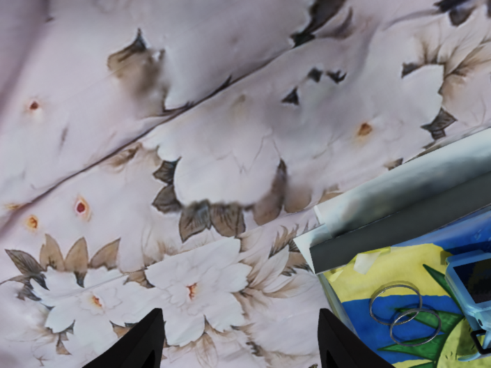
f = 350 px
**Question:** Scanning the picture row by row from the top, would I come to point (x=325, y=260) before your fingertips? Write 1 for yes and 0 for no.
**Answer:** 1

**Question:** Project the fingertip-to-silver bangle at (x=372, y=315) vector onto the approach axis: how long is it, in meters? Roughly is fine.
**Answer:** 0.14 m

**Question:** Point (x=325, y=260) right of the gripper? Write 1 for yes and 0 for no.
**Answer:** 1

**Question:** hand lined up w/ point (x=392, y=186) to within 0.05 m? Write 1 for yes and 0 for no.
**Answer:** 0

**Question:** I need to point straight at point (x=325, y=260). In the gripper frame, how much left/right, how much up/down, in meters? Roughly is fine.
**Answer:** 0.06 m right, 0.06 m down

